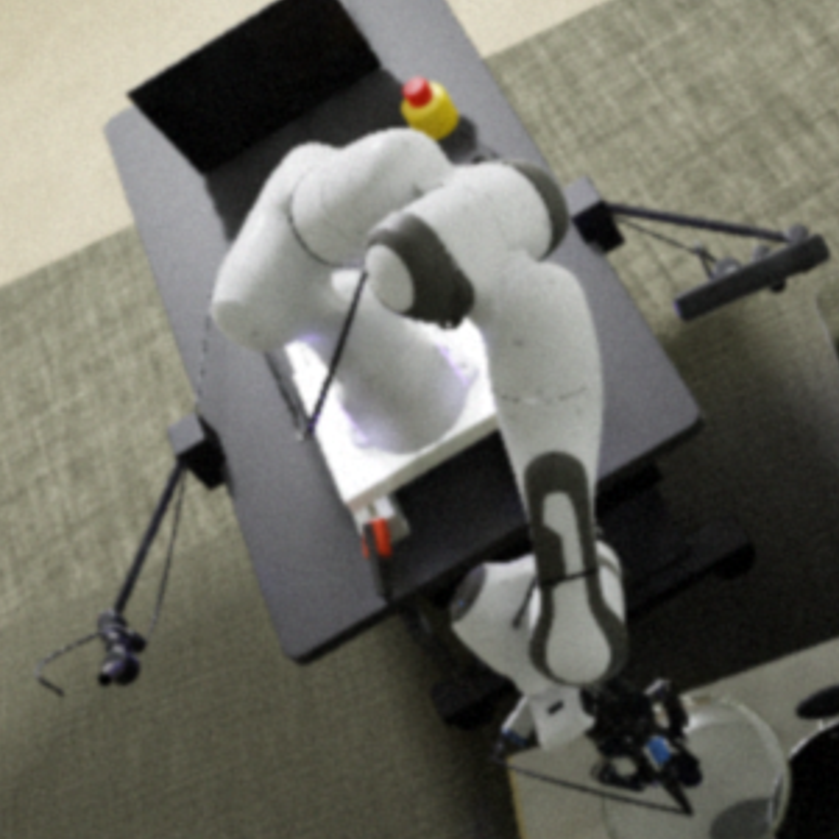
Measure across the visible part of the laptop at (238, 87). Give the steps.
Actual size ≈ 34.0 cm
Edge pixels: (164, 133), (354, 17)
Size in pixels = √((354 - 164)² + (133 - 17)²) = 223 px
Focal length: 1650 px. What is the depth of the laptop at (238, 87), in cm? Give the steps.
Depth = focal length · actual size / size in pixels = 1650 · 34.0 / 223 = 251.6 cm
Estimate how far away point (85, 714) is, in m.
3.099
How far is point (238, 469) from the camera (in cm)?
228.2
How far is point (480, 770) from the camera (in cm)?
272.6
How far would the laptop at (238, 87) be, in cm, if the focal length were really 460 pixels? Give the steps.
Depth = focal length · actual size / size in pixels = 460 · 34.0 / 223 = 70.1 cm
